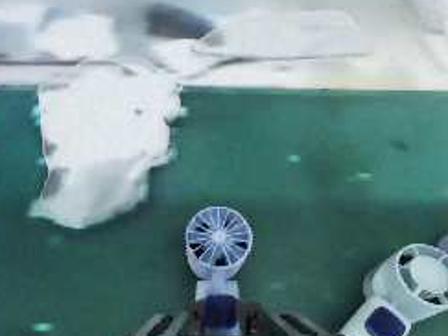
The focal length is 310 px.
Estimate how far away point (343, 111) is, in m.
0.411
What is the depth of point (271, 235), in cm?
31.5
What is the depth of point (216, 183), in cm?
34.6
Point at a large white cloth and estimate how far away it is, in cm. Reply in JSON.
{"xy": [82, 124], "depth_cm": 34.6}
